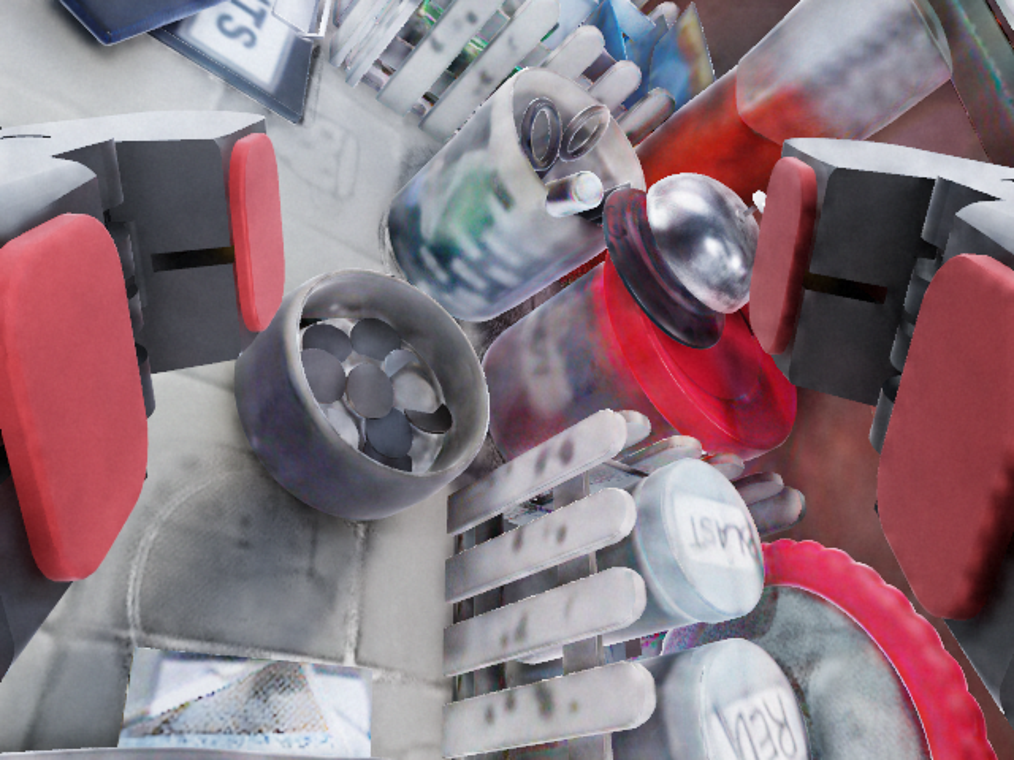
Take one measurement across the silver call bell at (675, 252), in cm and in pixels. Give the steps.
Physical size ≈ 6.7 cm
Opposite edges: (663, 332), (688, 174)
Size in the image = √((688 - 663)² + (332 - 174)²) = 160 px
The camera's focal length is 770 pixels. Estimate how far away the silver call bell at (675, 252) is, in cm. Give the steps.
Distance = focal length × physical size / size in the image = 770 × 6.7 / 160 = 32.2 cm
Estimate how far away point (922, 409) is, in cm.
8.4
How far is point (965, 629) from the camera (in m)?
0.075
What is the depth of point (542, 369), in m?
0.355
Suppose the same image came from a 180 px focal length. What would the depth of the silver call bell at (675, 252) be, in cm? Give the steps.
Distance = focal length × physical size / size in the image = 180 × 6.7 / 160 = 7.5 cm
